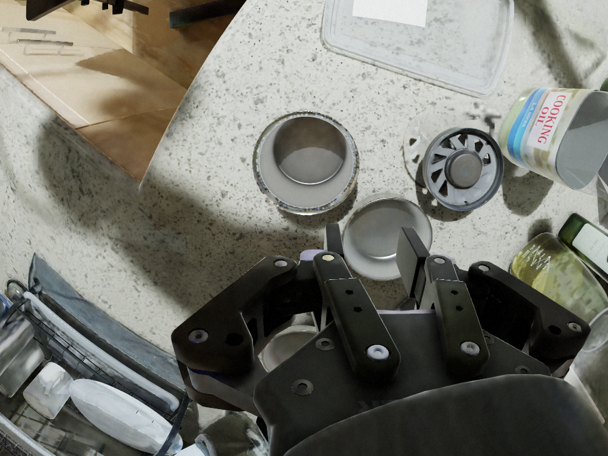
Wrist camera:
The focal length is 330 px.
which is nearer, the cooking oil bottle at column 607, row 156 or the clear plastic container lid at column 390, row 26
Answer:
cooking oil bottle
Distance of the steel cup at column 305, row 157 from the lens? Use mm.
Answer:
385
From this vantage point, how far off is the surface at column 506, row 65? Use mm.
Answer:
318
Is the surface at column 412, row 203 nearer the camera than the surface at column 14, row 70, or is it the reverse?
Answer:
surface at column 412, row 203
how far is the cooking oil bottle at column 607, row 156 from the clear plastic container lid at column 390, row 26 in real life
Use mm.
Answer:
266
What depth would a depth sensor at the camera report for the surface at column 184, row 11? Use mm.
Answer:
951
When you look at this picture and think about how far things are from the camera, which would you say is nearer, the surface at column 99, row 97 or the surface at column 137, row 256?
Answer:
surface at column 137, row 256
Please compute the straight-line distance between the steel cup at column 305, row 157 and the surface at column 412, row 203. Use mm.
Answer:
138
